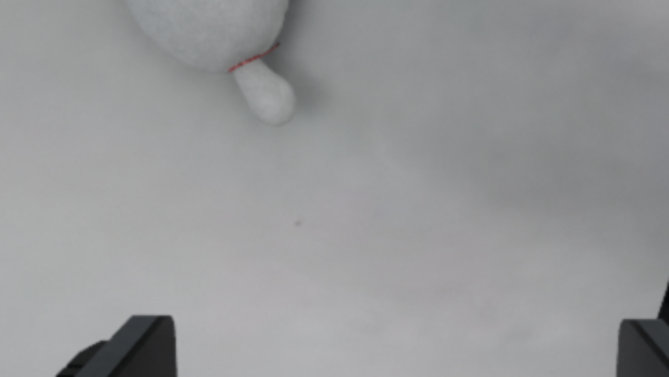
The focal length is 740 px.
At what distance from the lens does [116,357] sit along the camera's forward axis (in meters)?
0.123

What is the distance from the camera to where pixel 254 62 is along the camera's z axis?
372mm

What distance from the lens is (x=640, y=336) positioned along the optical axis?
4.98 inches

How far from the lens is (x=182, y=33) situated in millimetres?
353

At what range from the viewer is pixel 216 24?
1.146 feet

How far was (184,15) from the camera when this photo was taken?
0.347 m
